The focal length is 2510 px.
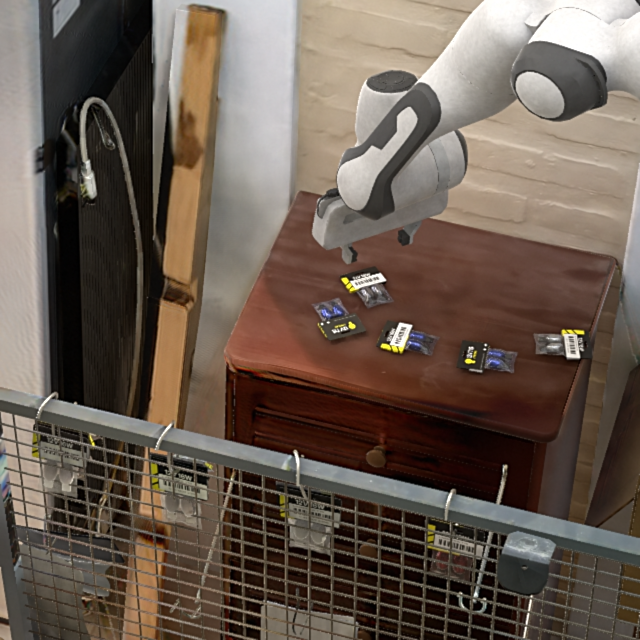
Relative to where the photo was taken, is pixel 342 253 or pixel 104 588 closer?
pixel 104 588

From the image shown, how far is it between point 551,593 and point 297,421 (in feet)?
2.406

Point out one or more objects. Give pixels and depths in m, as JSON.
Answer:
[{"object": "grey wire grid rack", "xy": [527, 532], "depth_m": 2.412}, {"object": "bulb packet", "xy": [185, 508], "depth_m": 2.580}]

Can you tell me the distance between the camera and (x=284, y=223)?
373.0 centimetres

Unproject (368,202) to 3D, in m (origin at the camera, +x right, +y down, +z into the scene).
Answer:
(0.063, -0.153, 3.259)

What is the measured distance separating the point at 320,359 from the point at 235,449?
1040 mm

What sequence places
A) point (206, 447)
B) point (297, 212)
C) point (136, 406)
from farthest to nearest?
1. point (136, 406)
2. point (297, 212)
3. point (206, 447)

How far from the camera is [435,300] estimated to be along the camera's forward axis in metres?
3.612

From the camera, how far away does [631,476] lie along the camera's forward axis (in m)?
3.530

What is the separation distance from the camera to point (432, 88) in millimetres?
3125

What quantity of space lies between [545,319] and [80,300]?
0.715 m

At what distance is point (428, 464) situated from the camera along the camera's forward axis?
11.565 ft

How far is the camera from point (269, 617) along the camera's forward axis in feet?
8.792

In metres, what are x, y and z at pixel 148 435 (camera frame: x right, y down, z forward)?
(-0.170, 0.114, 2.488)

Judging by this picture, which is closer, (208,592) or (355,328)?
(355,328)

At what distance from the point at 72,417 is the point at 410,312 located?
115.5 cm

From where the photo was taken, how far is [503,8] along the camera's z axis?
9.898 feet

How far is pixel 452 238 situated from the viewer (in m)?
3.718
